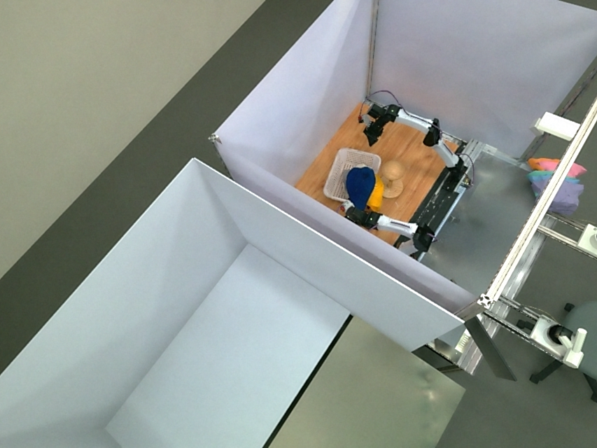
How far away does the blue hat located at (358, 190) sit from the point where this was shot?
7.0 ft.
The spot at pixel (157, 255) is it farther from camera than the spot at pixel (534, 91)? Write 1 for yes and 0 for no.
0
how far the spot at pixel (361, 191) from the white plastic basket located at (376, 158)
1.0 ft.
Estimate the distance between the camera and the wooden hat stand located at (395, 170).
6.8 ft.
